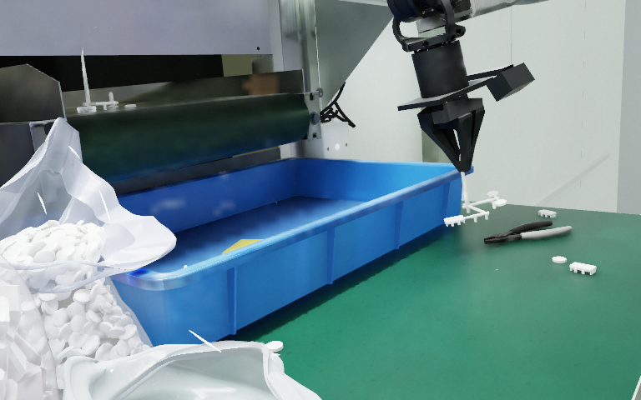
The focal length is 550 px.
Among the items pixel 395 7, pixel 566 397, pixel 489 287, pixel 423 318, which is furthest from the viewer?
pixel 395 7

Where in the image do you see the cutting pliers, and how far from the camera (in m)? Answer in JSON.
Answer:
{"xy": [520, 230], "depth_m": 0.730}

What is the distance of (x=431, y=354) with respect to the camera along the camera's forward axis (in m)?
0.437

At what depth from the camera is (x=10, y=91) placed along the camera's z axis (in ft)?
2.087

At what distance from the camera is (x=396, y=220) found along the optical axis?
2.231 feet

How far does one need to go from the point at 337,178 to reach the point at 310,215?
0.414ft

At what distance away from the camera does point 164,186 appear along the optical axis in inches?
32.76

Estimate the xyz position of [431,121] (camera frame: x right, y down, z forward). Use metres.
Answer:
(0.133, -0.094, 0.652)

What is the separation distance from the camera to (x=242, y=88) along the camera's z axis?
1001 millimetres

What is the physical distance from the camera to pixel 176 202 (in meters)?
0.847

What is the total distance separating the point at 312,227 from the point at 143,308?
171 mm

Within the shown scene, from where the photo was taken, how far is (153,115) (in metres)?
0.686

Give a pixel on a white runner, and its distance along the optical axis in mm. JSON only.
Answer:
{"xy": [452, 219], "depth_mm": 655}

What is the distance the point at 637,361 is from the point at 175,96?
94.1cm

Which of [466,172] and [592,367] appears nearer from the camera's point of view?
[592,367]

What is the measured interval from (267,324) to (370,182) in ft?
1.541

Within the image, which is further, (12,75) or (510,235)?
(510,235)

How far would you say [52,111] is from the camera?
593 mm

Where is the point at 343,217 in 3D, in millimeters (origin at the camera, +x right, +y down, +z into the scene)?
(24, 19, 567)
